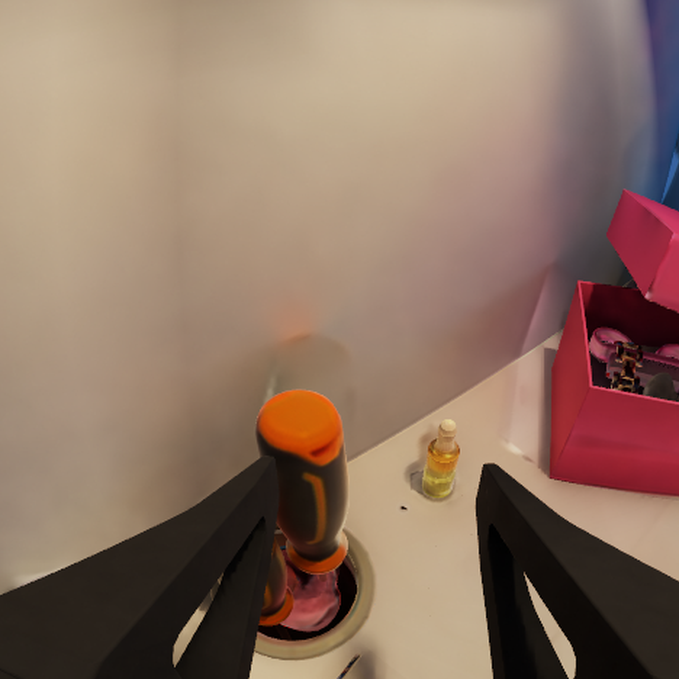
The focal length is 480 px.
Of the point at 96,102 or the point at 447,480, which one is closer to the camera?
the point at 96,102

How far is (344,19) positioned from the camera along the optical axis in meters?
0.122

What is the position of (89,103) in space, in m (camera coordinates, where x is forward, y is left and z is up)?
(0.099, 0.065, 0.057)

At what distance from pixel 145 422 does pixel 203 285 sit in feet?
0.187

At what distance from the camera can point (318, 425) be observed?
14.3cm

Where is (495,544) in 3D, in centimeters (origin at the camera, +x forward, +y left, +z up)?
(9.5, -3.3, -4.6)

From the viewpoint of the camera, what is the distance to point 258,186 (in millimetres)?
141

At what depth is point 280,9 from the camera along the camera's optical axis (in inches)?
4.37

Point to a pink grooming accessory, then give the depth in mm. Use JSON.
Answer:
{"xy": [678, 372], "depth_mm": 227}

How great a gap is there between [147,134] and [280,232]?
0.056 meters

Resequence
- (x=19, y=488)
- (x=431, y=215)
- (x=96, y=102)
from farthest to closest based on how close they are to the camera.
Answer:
(x=431, y=215) → (x=19, y=488) → (x=96, y=102)

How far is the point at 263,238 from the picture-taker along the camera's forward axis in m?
0.152

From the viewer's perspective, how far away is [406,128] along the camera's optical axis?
15.9 cm

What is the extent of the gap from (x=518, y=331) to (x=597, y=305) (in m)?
0.053

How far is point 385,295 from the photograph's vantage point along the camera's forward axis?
0.199m

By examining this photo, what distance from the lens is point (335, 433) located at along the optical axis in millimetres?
145

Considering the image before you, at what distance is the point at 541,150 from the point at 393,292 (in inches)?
4.15

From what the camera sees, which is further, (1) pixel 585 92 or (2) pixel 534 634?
(1) pixel 585 92

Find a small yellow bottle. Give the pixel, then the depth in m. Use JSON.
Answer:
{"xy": [446, 464], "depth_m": 0.213}
